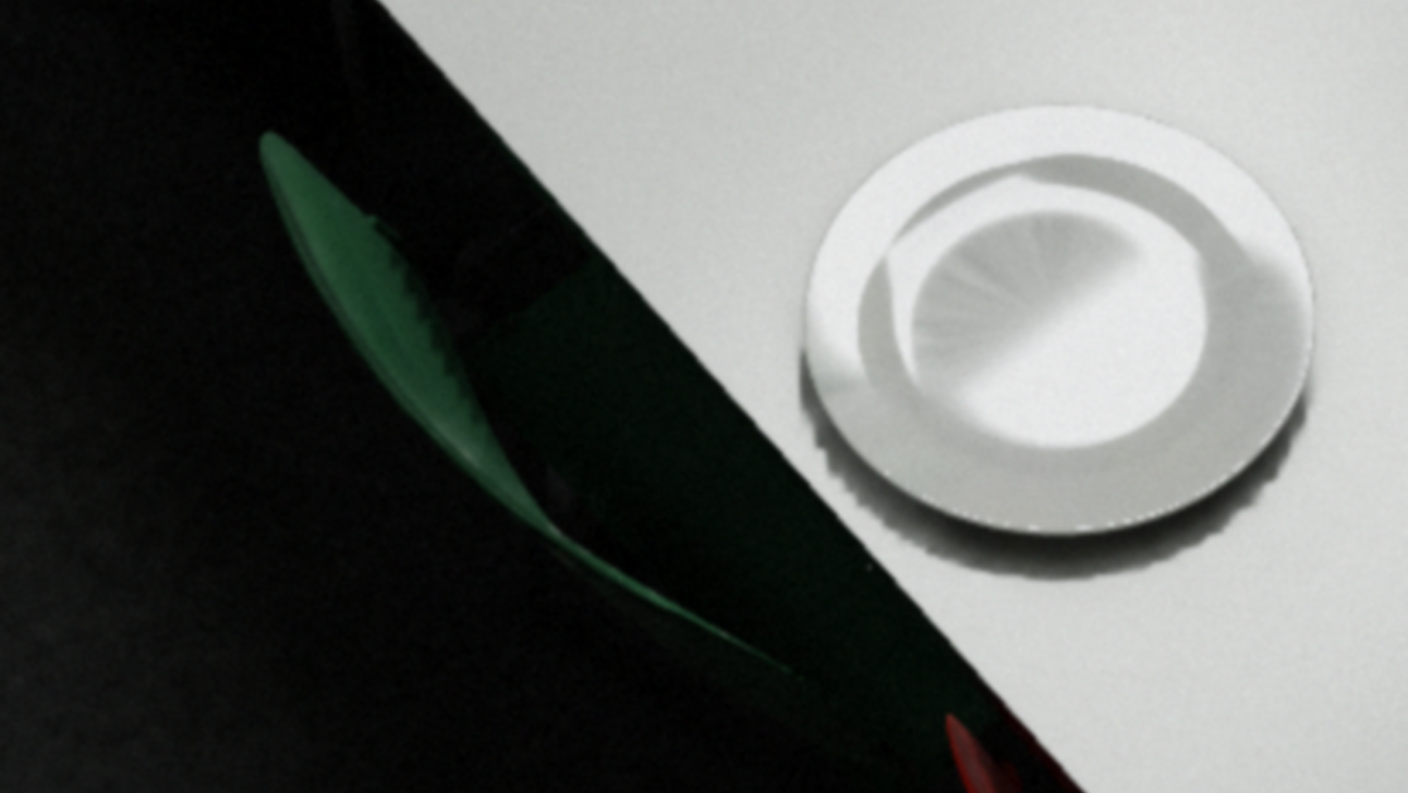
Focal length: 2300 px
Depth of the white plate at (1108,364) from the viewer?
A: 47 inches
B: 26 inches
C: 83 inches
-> A
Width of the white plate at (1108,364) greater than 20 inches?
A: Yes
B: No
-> B
